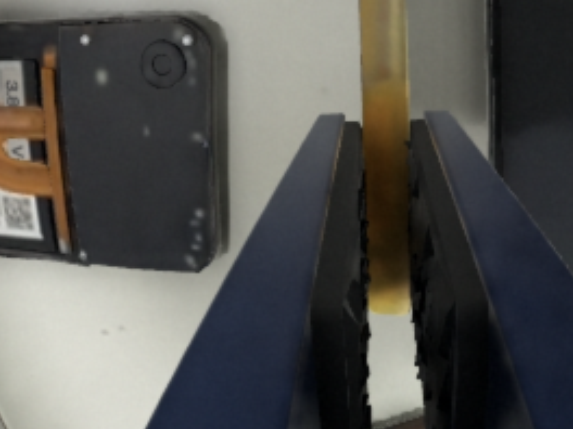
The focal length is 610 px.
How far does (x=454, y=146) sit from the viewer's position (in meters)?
0.064

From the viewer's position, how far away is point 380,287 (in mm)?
87

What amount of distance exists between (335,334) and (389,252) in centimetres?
5.0

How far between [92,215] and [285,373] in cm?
15.4

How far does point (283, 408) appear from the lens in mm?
27

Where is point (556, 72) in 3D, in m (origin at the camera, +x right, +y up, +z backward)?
(0.070, 0.038, -0.144)

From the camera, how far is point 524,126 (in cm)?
15.1

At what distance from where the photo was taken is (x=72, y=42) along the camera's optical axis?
6.04 inches

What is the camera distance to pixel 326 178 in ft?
0.187

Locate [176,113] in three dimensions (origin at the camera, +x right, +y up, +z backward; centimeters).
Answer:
(-2.9, 2.6, -15.7)

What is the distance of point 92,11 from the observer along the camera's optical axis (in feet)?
0.520

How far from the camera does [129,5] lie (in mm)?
156

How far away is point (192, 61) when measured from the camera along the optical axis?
0.151m

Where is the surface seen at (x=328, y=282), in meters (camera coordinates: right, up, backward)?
(0.003, -0.004, -0.040)
